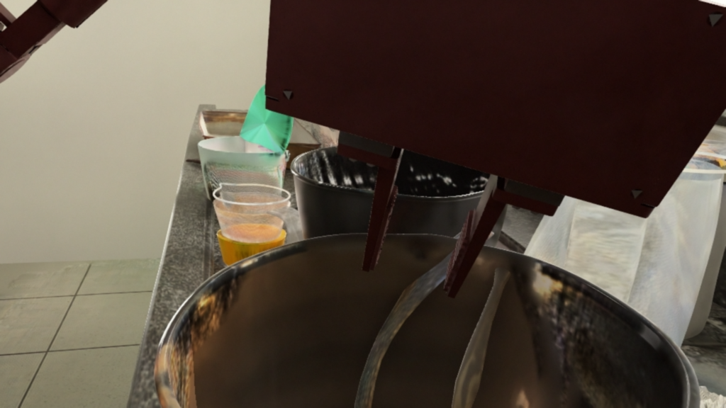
depth check: the spot at pixel x=465, y=394 vs the clear measuring cup at pixel x=252, y=212, which is farther The clear measuring cup at pixel x=252, y=212.
depth check: the spot at pixel x=605, y=151 vs the spot at pixel x=258, y=377, which is farther The spot at pixel x=258, y=377.
depth check: the utensil at pixel x=410, y=301 vs the spot at pixel x=667, y=375, which is farther The utensil at pixel x=410, y=301.
depth check: the spot at pixel x=213, y=146 vs the spoon at pixel x=475, y=350, which is farther The spot at pixel x=213, y=146.
depth check: the spot at pixel x=482, y=357 vs the spot at pixel x=473, y=125, which is farther The spot at pixel x=482, y=357.
